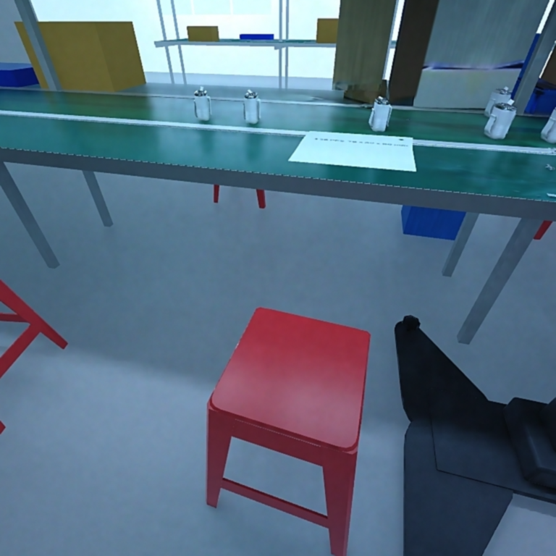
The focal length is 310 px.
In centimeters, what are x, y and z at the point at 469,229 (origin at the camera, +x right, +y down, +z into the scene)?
(86.4, -21.7, 141.8)

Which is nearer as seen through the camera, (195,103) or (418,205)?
(418,205)

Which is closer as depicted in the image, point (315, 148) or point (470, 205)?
point (470, 205)

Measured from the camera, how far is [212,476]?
739mm

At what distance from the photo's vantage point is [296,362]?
2.162 feet

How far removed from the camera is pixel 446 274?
62.50 inches

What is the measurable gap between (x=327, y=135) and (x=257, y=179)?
1.111 feet

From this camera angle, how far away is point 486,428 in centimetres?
94.4

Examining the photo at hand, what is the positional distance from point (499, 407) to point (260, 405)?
85.8 cm

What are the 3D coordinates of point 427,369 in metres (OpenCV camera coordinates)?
(0.527, 0.323, 1.107)

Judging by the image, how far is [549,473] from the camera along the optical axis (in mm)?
786

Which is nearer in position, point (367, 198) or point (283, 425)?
point (283, 425)

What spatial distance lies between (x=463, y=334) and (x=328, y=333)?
807 mm

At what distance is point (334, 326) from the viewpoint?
2.412 ft

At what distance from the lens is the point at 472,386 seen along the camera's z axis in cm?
105.6

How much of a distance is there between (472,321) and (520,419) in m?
0.380

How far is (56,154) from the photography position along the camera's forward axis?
81.6 cm

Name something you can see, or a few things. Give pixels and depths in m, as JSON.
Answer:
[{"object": "red stool", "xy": [291, 393], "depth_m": 0.604}, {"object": "white paper", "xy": [396, 153], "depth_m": 0.802}, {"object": "white canister", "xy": [203, 103], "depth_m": 1.027}]
